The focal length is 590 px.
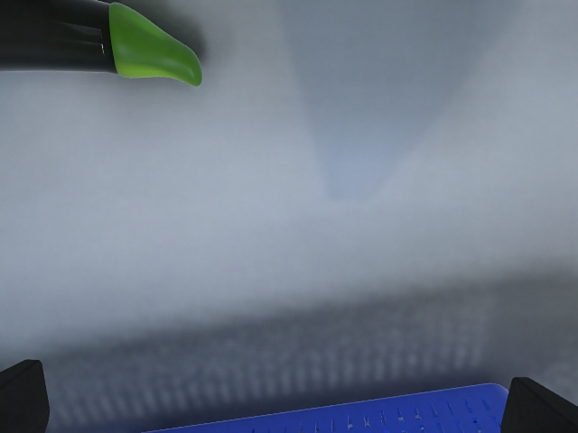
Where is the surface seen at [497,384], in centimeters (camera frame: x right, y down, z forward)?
(9.9, 8.0, 28.1)

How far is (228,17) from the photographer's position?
0.220 meters

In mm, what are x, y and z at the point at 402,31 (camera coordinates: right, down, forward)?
(42, -69, 221)

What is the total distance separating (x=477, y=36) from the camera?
22.1 cm

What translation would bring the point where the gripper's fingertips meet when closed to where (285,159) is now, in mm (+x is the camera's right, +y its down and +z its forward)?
(1, -58, 128)

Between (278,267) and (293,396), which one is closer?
(278,267)

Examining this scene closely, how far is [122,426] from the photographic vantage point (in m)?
0.307

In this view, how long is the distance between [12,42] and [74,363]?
0.527 ft

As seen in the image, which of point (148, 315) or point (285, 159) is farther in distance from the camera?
point (148, 315)

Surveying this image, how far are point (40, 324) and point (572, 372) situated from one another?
25.6cm

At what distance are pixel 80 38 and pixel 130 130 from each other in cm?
4.8

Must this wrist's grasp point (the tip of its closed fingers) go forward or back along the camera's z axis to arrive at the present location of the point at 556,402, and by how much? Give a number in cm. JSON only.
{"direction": "back", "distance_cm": 1.7}

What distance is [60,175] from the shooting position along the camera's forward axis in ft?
0.814

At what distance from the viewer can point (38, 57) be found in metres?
0.201

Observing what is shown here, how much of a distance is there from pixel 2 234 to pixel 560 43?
24.2cm

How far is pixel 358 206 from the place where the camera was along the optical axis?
25.2 centimetres

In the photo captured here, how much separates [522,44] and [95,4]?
155 millimetres

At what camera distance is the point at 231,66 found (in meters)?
0.228

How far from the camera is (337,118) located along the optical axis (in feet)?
0.774

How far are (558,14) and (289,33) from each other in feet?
0.325

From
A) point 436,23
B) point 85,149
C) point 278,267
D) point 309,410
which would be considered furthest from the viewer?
point 309,410

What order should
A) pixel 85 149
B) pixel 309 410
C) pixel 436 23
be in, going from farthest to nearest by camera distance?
pixel 309 410 > pixel 85 149 > pixel 436 23

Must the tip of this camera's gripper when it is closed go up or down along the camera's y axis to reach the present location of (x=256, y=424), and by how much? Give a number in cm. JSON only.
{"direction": "down", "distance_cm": 6.5}

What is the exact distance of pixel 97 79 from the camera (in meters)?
0.231

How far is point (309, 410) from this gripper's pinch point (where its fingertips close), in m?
0.183

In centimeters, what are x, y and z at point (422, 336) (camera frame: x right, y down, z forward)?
(6.3, 5.7, 28.0)
